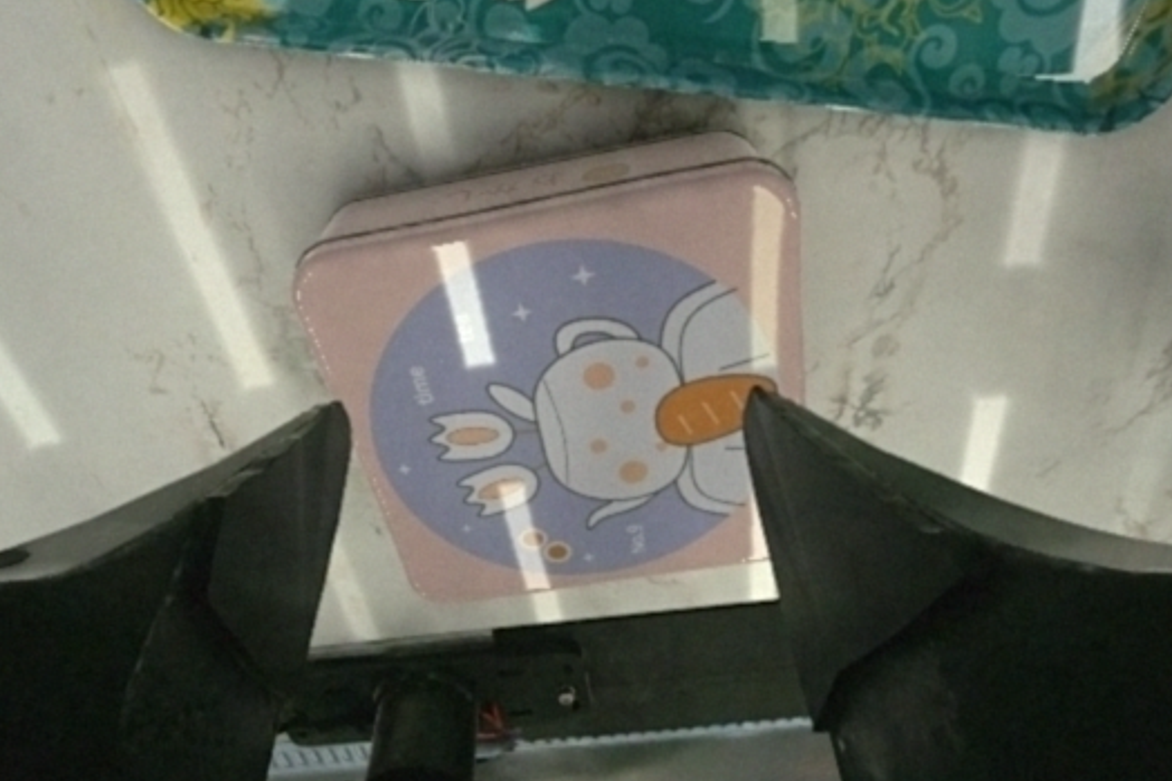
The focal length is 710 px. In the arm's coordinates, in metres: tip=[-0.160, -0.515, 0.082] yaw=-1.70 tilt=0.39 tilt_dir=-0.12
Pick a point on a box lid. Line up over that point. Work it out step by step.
Box lid: pixel (470, 424)
Spot straight below the gripper: (538, 157)
Error right in the image ≈ -0.029 m
Error up in the image ≈ -0.087 m
Image right, in the arm's axes = (cos(yaw), sin(yaw)) = (cos(-1.70), sin(-1.70)) = (-0.129, -0.992)
Image up, in the arm's axes = (-sin(yaw), cos(yaw)) = (0.992, -0.129)
Move = error right × image right + error up × image up = -0.029 × (-0.129, -0.992) + (-0.087) × (0.992, -0.129) = (-0.083, 0.040) m
Target = tip + move = (-0.160, -0.515) + (-0.083, 0.040) = (-0.243, -0.475) m
Length of the move = √((-0.083)² + 0.040²) = 0.092 m
Lined up to begin with (within 0.02 m)? 0.092 ≥ 0.02, so no
